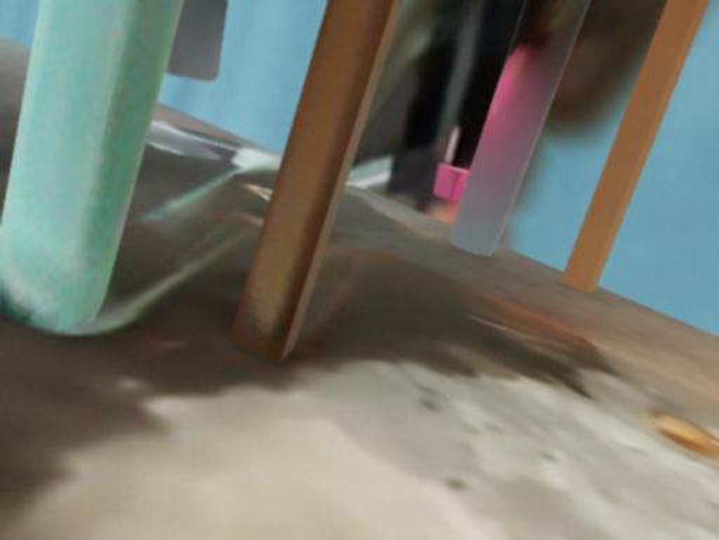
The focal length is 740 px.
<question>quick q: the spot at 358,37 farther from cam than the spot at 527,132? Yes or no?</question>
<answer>no</answer>
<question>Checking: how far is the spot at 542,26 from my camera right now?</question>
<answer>I'd say 55.6 centimetres.</answer>
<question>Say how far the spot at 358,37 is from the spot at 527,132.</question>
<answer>Somewhere around 33.8 centimetres.</answer>
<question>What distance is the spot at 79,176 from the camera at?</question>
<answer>25.4 centimetres or so.</answer>
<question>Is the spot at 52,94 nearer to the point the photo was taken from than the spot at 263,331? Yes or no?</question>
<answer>yes</answer>
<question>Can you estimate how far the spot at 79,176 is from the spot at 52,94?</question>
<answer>I'd say 2.8 centimetres.</answer>
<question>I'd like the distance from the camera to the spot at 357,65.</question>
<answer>It's roughly 27.3 centimetres from the lens.</answer>
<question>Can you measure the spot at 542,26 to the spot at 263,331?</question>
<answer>That's roughly 37.3 centimetres.</answer>
